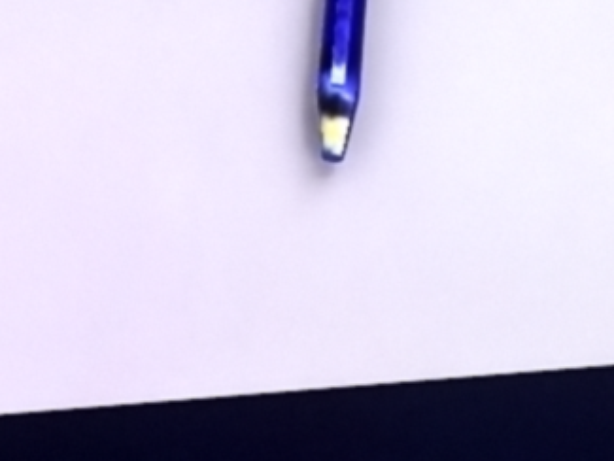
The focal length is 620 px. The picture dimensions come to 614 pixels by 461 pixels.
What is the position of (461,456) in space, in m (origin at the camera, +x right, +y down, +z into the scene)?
(0.031, 0.044, 0.120)

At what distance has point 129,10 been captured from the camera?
149 millimetres

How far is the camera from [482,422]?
0.397 feet

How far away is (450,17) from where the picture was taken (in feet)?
0.476

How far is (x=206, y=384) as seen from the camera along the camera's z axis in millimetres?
127

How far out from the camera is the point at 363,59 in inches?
5.64

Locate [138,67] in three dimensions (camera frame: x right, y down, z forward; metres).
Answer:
(-0.036, -0.036, 0.145)

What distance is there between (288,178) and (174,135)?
0.026 metres

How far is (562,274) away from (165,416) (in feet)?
0.279

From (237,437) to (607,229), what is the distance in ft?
0.292

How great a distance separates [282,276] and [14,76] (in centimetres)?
7.2

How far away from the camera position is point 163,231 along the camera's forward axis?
13.5cm

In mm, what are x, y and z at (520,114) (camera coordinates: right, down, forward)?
(50, -27, 138)

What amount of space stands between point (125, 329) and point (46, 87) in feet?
0.182

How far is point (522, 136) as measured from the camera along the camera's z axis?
0.448 ft

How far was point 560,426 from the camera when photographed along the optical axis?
120mm

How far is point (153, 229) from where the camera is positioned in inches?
5.34
